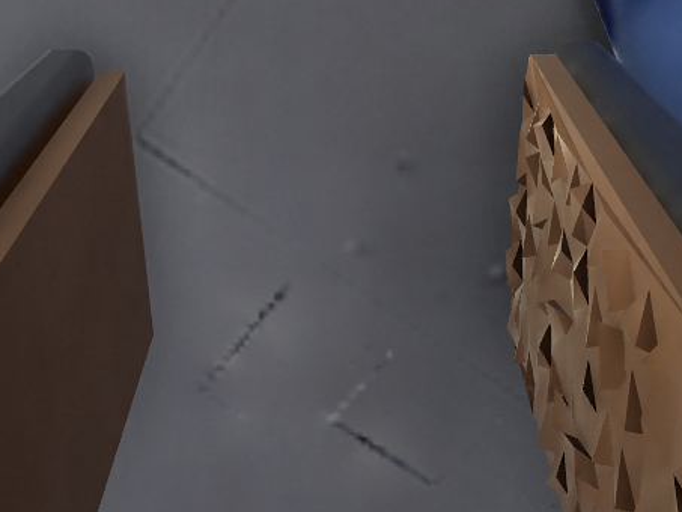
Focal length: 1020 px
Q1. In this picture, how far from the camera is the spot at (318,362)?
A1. 11.5 centimetres from the camera.

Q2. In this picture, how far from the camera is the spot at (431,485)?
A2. 12.2 centimetres from the camera.

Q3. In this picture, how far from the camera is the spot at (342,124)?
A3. 10.2 centimetres from the camera.

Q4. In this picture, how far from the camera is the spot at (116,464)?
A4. 12.3 centimetres from the camera.

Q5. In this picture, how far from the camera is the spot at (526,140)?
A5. 8.0 centimetres from the camera.

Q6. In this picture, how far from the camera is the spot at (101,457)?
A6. 7.1 centimetres from the camera.

